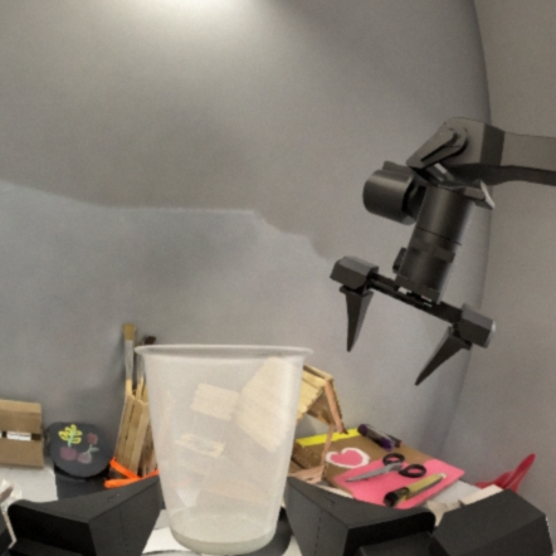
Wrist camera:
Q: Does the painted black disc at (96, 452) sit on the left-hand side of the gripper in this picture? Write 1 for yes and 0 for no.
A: 1
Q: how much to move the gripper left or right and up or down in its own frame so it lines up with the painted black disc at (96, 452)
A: 16.0 centimeters to the left, 12.2 centimeters down
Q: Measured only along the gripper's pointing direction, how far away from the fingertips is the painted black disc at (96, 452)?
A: 22.5 centimeters
